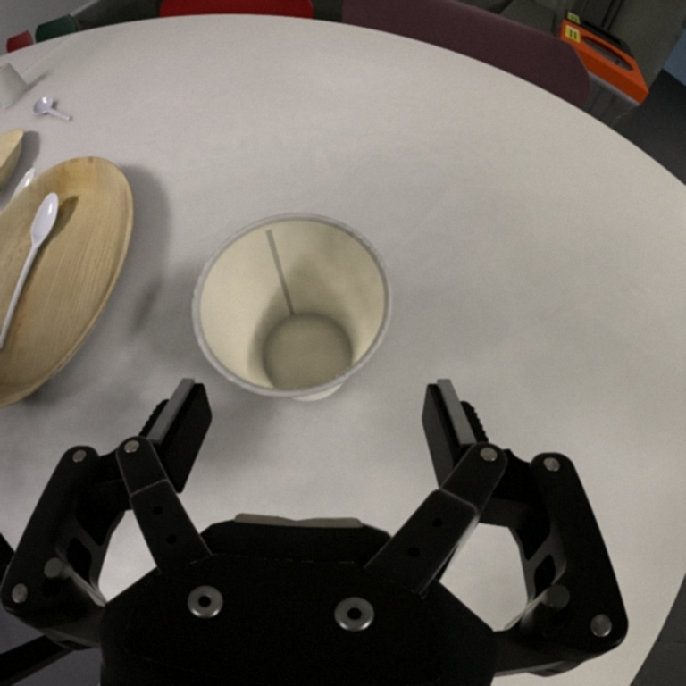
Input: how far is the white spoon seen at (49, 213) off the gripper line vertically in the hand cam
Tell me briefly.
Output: Should be 76 millimeters up.
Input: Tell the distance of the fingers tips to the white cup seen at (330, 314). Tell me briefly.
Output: About 78 millimeters straight-line.
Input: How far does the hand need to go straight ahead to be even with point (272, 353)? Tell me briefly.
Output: It's 64 millimeters.
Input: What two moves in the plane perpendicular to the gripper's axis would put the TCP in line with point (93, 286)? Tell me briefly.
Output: The gripper should go 190 millimeters left and 11 millimeters up.
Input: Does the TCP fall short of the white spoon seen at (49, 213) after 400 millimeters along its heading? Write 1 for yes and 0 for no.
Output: 0
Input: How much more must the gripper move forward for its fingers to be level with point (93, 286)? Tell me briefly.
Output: Roughly 106 millimeters.
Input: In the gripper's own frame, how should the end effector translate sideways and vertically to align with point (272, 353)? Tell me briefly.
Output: It's 32 millimeters left and 25 millimeters down.
